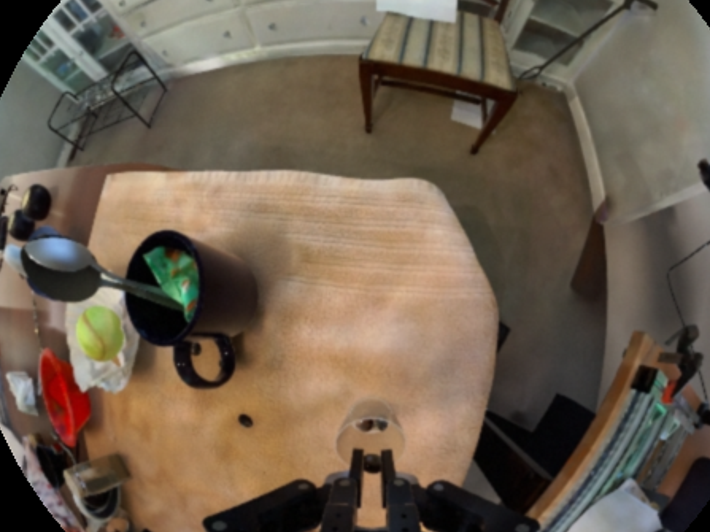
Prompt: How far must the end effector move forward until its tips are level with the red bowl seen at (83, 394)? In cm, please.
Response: 7 cm

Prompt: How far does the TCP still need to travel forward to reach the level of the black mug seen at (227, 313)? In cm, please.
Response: 3 cm

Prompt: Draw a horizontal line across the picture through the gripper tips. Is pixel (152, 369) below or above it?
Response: above

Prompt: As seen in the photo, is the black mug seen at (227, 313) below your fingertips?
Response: no

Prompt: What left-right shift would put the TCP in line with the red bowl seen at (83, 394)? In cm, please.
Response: 41 cm left

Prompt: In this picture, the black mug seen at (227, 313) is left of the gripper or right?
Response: left

